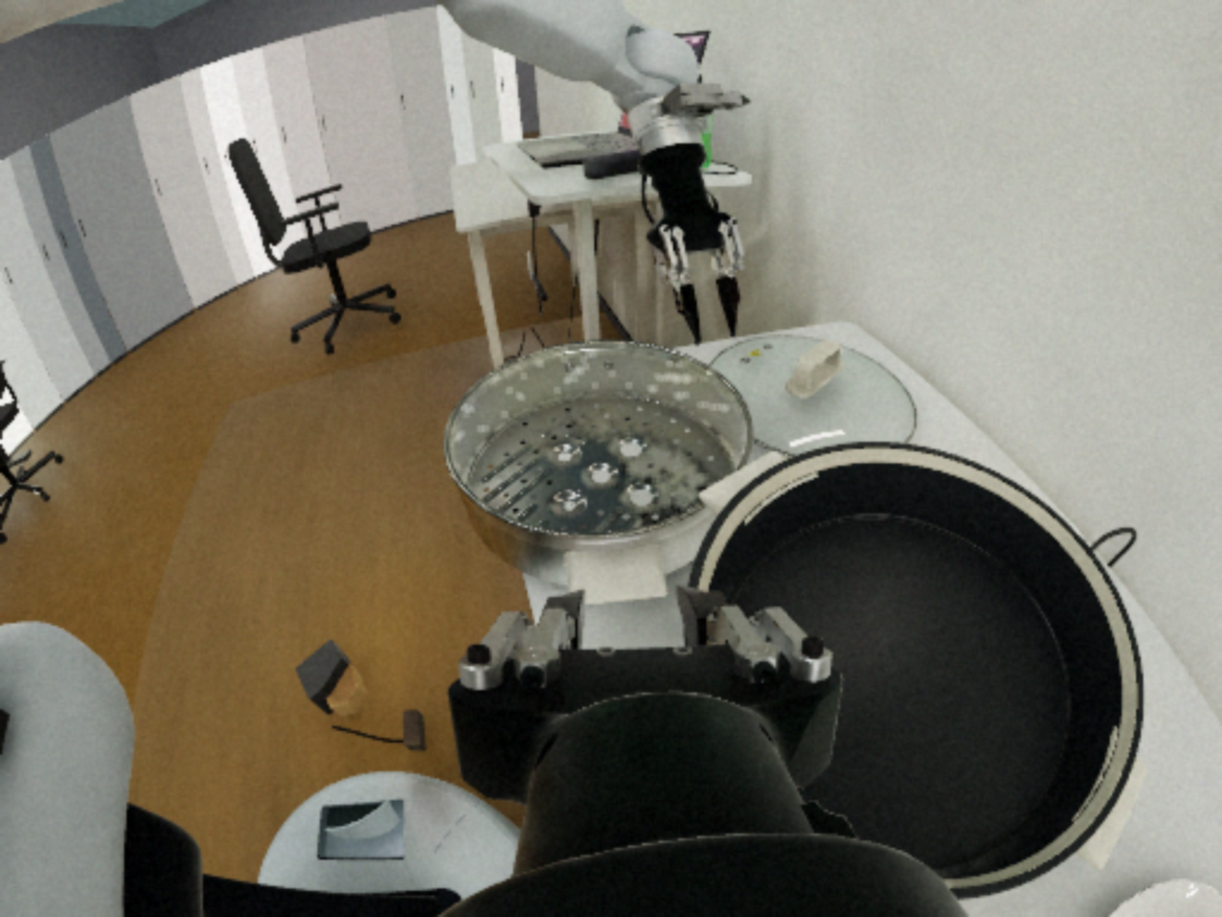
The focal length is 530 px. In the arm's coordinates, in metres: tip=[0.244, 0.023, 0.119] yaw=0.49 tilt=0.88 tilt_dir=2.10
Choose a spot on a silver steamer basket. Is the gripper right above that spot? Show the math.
Silver steamer basket: at (540, 390)
Going straight down, the gripper lands at: (636, 730)
Gap right in the image ≈ -0.102 m
Gap up in the image ≈ 0.392 m
Image right, in the arm's axes = (cos(yaw), sin(yaw)) = (cos(0.49), sin(0.49)) = (0.882, 0.471)
Image up, in the arm's axes = (-sin(yaw), cos(yaw)) = (-0.471, 0.882)
Move = gap right · image right + gap up · image up = -0.102 · (0.882, 0.471) + 0.392 · (-0.471, 0.882) = (-0.275, 0.298) m
Target = tip + move = (0.244, 0.023) + (-0.275, 0.298) = (-0.031, 0.321) m
Distance to move = √((-0.275)² + 0.298²) = 0.405 m
Lined up (within 0.02 m)? 0.405 ≥ 0.02, so no
